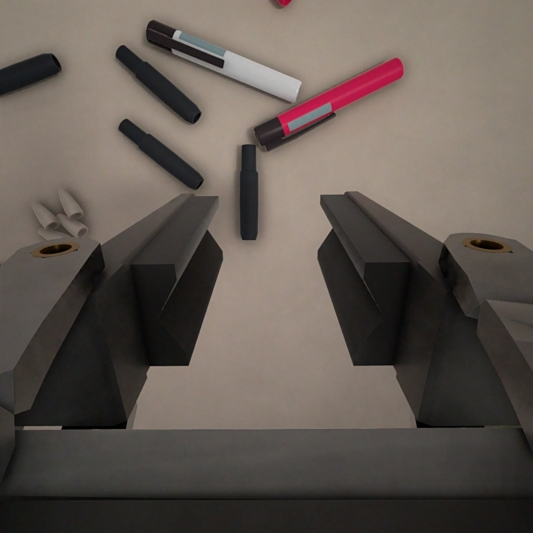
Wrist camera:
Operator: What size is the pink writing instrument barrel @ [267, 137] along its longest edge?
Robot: Approximately 8.3 cm.
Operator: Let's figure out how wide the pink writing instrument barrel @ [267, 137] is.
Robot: Approximately 1.3 cm.
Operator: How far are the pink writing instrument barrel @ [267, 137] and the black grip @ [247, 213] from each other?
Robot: Approximately 4.1 cm.
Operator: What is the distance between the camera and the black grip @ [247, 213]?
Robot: Approximately 18.0 cm.
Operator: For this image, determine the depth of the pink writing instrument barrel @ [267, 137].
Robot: Approximately 17.5 cm.
